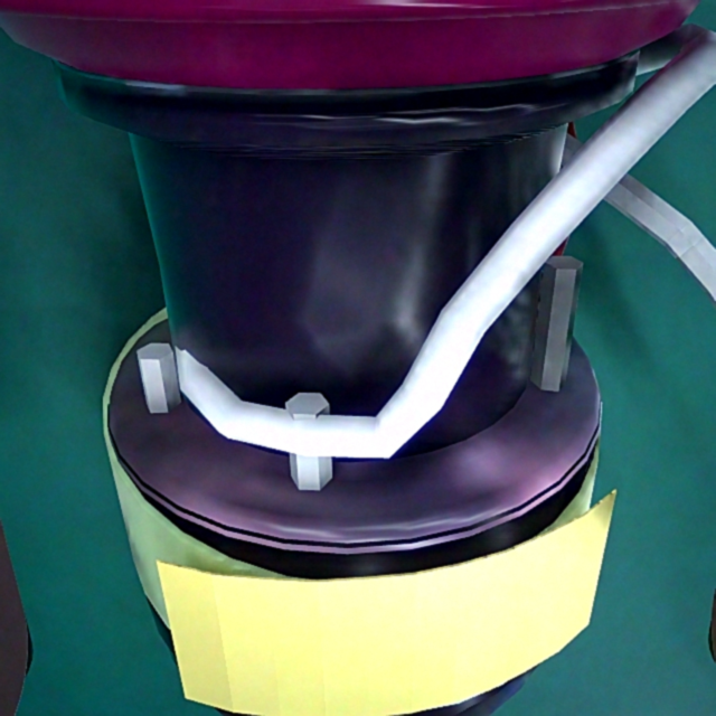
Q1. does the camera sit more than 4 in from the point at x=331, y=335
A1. No.

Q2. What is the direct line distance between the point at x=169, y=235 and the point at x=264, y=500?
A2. About 1 in.

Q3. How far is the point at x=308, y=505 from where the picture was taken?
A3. The point at x=308, y=505 sits about 3 in away.

